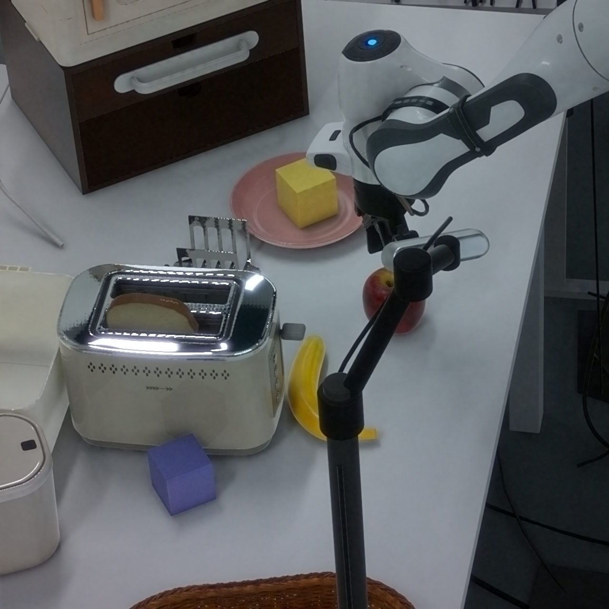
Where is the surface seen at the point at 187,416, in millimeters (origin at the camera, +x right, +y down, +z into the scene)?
(-138, 132, 2900)

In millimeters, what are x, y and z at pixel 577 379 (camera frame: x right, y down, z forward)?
(457, 125, 4115)

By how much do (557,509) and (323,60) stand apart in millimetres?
849

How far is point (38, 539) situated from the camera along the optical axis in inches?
110.73

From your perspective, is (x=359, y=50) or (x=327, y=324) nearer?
(x=359, y=50)

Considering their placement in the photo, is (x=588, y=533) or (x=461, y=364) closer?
(x=461, y=364)

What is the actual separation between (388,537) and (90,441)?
1.285 feet

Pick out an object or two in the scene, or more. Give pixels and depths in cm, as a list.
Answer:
- yellow banana (311, 352): 303.6 cm
- bread slice (140, 312): 284.2 cm
- silver metal rack (213, 256): 315.0 cm
- cord (27, 213): 328.2 cm
- yellow cube (313, 192): 323.5 cm
- purple cube (192, 487): 287.3 cm

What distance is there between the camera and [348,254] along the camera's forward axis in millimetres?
3224

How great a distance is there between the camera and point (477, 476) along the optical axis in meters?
2.906

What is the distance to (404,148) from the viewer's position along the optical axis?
9.032 feet

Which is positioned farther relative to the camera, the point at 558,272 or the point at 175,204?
the point at 558,272

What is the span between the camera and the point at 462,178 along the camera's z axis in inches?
131.12

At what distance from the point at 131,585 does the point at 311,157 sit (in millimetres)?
557

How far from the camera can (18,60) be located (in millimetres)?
3413

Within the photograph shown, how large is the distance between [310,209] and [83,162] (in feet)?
1.050

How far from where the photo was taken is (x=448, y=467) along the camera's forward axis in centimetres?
291.9

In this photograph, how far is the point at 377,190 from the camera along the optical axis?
2.937 metres
